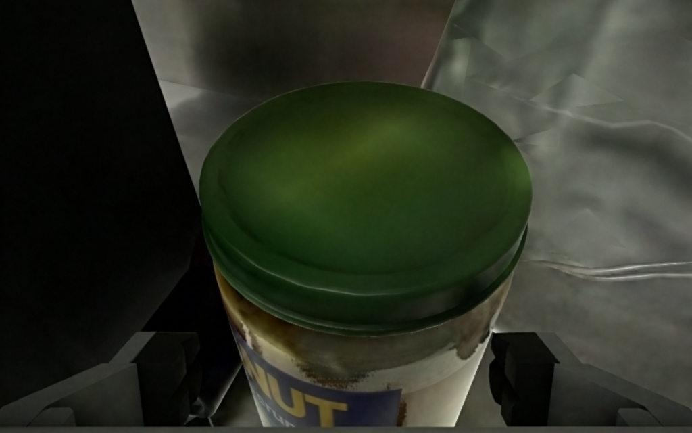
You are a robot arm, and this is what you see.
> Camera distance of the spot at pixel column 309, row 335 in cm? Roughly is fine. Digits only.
10
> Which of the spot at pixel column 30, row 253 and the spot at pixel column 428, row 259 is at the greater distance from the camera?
spot at pixel column 30, row 253
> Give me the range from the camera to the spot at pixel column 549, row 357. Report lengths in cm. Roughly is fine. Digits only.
11
